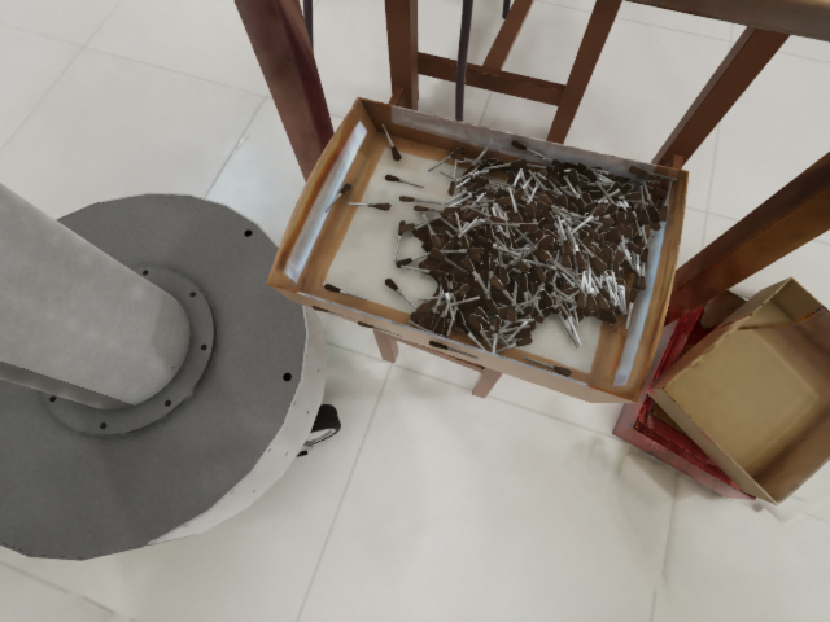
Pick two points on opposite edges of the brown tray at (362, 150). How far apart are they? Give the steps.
Physical span: about 35.5 cm
Opposite edges: (308, 176), (670, 297)
Span in pixels = sqrt((670 - 308)^2 + (297 - 176)^2) = 382 px
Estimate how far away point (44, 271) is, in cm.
41.3
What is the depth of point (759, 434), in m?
0.828
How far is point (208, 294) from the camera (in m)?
0.688
